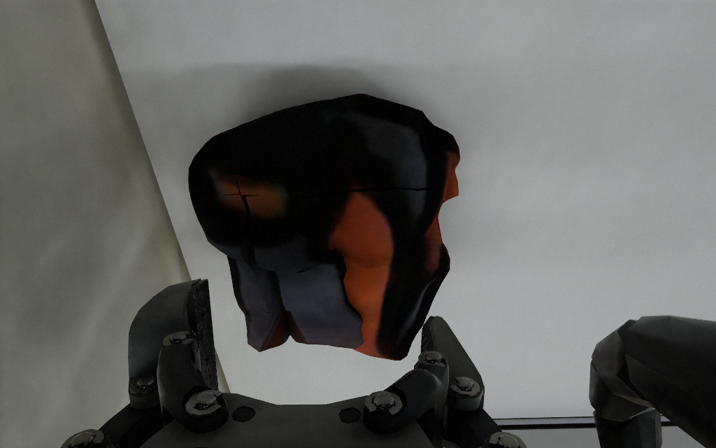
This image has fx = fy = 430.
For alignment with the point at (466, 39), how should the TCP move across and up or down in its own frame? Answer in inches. Right by 2.8 in, then up by 4.9 in
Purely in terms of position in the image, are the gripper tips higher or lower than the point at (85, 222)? Lower
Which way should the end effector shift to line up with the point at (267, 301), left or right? Left
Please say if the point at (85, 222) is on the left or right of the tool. Left
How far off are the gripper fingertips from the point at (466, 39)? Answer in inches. 6.2 in
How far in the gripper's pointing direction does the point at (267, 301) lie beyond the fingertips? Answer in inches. 1.1 in
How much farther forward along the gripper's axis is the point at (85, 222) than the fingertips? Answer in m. 0.034 m
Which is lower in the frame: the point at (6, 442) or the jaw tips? The point at (6, 442)
